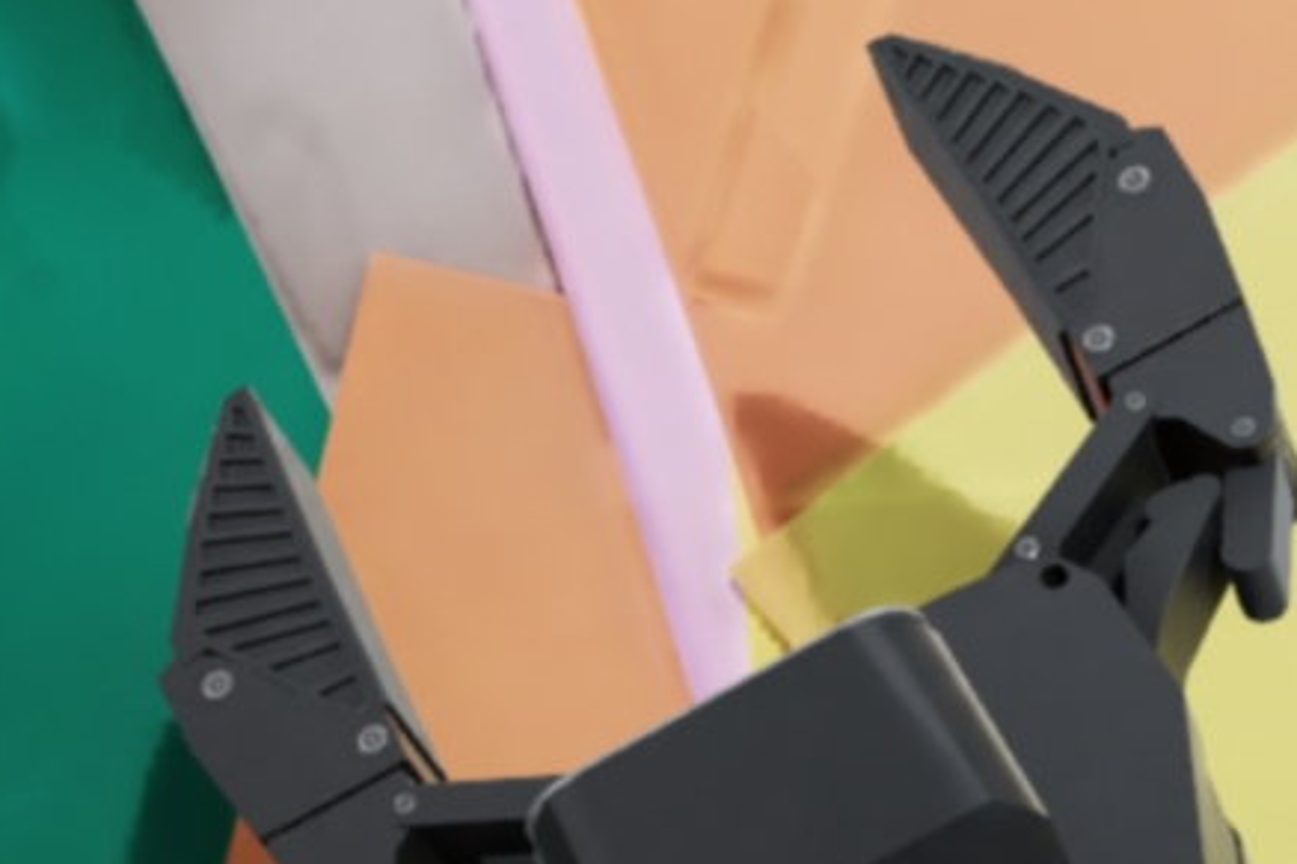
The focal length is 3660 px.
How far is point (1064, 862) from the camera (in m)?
0.369
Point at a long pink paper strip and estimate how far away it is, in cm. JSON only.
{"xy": [657, 354], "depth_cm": 69.4}
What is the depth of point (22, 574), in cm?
70.7
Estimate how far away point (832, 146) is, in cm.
69.7
